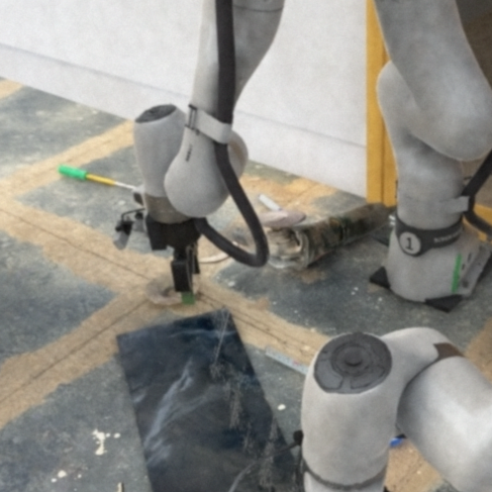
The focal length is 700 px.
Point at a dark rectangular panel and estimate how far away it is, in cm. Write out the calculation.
Location: (182, 388)
Endpoints: (142, 448), (275, 417)
Apparent span = sqrt((275 - 142)^2 + (448 - 417)^2) = 137 px
Real span: about 19.9 cm
Depth = focal length * real span / apparent span = 700 * 19.9 / 137 = 101.7 cm
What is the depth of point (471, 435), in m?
0.60
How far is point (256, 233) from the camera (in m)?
1.04
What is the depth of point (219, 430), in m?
1.04
